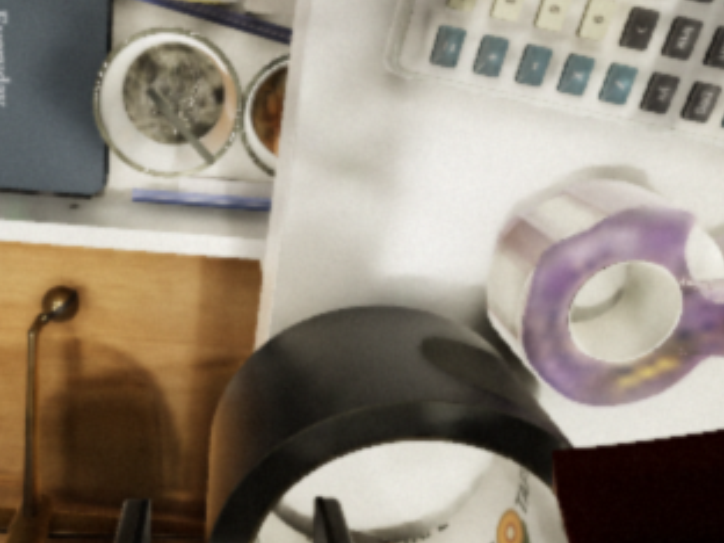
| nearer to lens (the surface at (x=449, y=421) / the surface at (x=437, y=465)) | surface at (x=449, y=421) |
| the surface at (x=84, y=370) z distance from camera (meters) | 0.994 |
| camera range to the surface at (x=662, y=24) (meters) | 0.168 |
